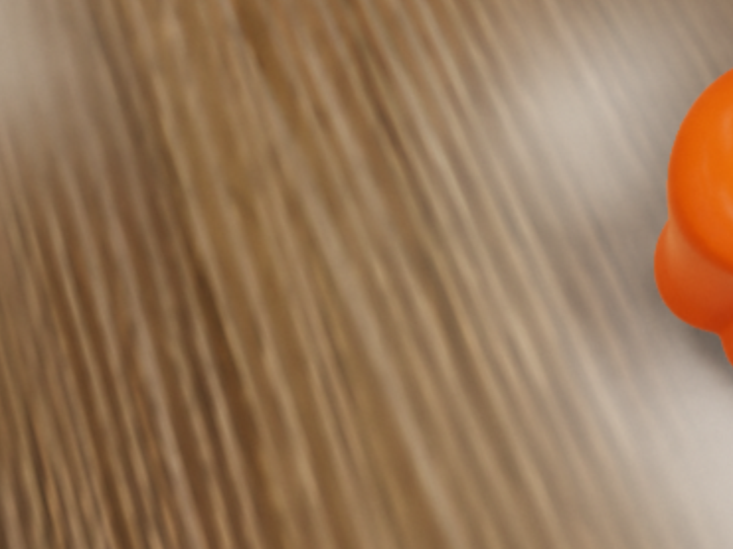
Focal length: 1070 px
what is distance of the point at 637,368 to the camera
approximately 171 mm

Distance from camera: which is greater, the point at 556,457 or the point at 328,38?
the point at 328,38

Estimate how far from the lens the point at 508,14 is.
approximately 192 mm

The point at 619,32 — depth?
approximately 188 mm

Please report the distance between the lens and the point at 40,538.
approximately 177 mm

